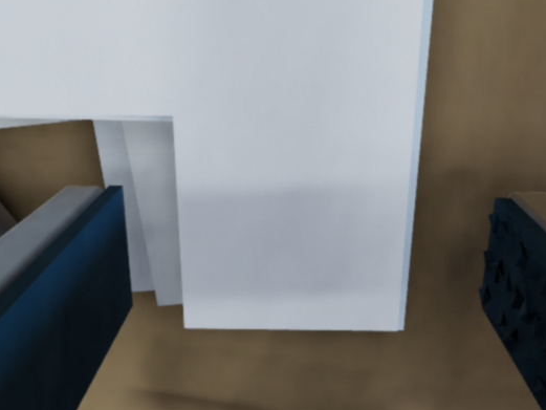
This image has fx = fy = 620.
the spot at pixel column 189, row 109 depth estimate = 99 mm
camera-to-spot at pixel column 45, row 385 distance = 65 mm
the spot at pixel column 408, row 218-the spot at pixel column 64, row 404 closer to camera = the spot at pixel column 64, row 404
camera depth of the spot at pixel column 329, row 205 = 103 mm
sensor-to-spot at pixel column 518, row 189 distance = 126 mm
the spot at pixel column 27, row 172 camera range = 131 mm
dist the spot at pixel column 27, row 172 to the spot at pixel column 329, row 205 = 67 mm
